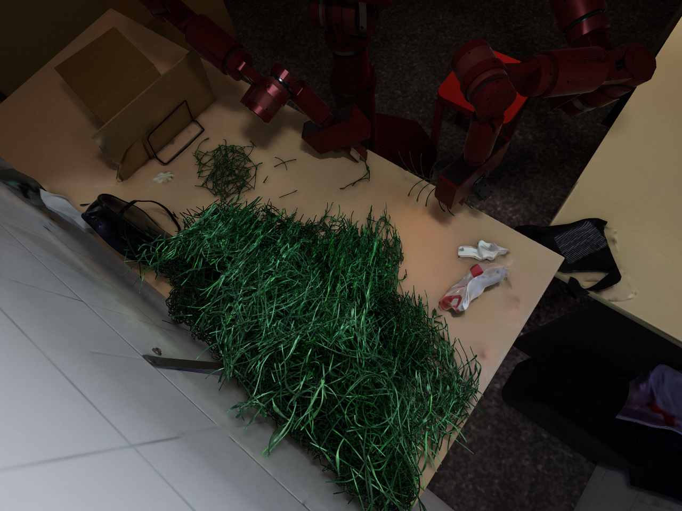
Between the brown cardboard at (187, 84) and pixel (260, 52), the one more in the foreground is the brown cardboard at (187, 84).
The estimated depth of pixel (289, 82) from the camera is 73.4 centimetres.
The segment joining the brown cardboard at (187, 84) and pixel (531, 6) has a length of 209.7 centimetres.
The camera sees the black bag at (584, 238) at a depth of 87.1 centimetres.
